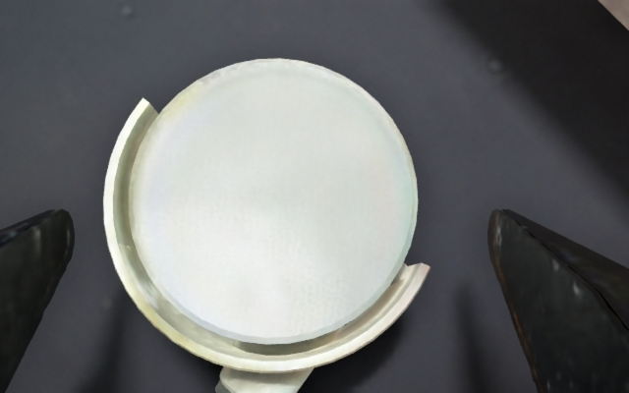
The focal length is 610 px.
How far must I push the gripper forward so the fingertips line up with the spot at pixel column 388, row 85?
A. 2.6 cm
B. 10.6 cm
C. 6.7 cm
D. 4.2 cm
D. 4.2 cm

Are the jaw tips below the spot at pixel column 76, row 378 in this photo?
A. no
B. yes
A. no

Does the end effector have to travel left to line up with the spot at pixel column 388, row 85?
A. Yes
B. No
B. No

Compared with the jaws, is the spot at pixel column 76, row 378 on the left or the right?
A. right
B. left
B. left

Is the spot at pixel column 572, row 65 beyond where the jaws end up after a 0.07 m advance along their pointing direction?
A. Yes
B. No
B. No

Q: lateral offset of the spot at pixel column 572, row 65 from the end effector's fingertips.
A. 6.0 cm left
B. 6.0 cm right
B. 6.0 cm right

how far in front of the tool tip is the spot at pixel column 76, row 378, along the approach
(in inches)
0.3 in

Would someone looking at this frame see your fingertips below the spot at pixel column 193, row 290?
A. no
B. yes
A. no

